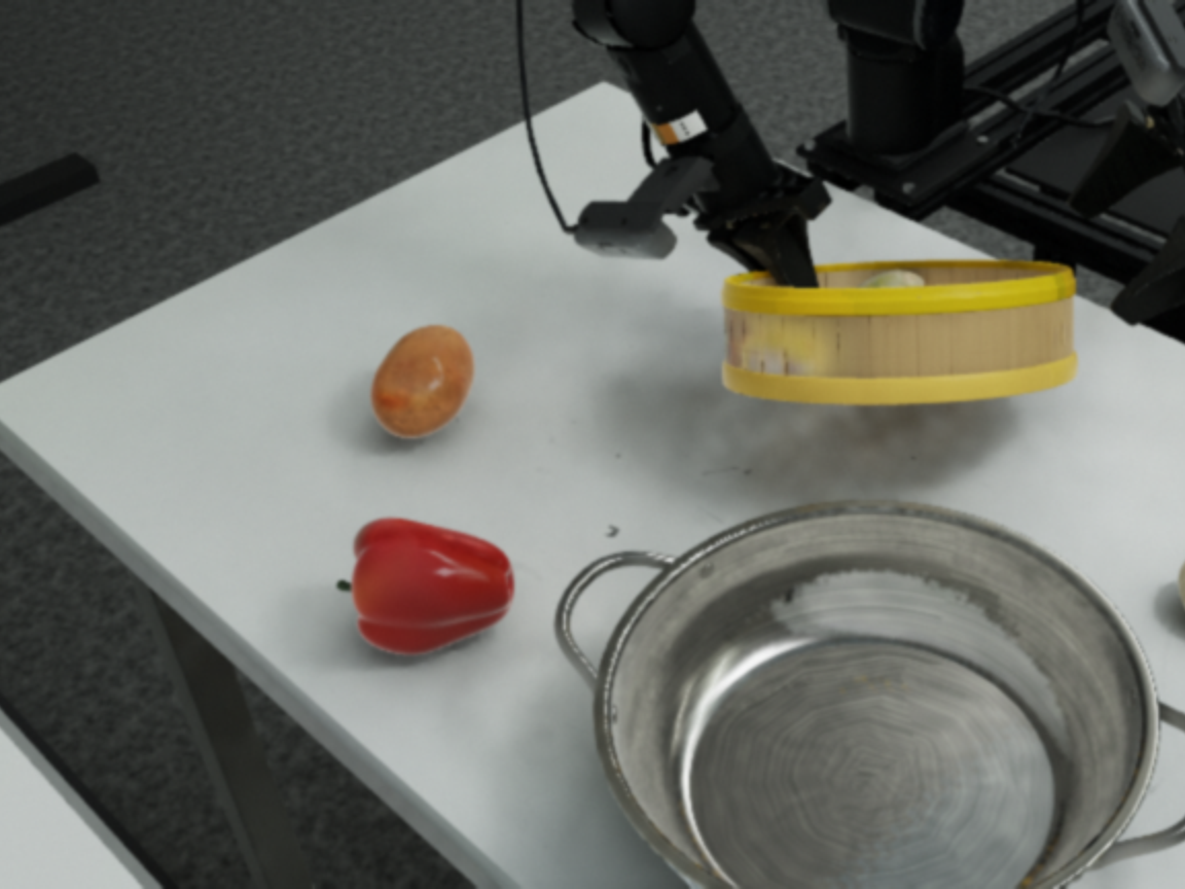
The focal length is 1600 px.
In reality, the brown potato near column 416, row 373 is 0.085 metres wide.
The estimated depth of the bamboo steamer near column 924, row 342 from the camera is 0.900 metres.
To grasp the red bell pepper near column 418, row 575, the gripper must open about 0.091 metres.
